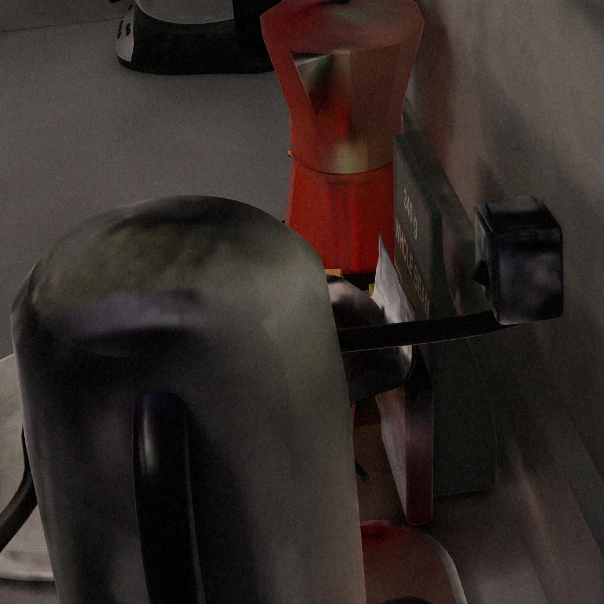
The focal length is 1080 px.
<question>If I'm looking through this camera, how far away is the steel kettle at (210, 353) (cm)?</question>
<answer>36.9 centimetres</answer>
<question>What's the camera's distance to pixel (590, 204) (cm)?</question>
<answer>48.7 centimetres</answer>
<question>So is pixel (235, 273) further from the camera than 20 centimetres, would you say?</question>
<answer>Yep</answer>
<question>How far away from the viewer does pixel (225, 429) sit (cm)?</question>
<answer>37.9 centimetres</answer>
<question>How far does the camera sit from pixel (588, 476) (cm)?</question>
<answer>52.2 centimetres</answer>
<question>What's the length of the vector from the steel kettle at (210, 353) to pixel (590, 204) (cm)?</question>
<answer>20.9 centimetres</answer>
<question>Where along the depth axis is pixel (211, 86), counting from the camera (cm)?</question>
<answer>114.5 centimetres</answer>
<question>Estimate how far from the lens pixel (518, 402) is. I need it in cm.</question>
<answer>58.8 centimetres</answer>
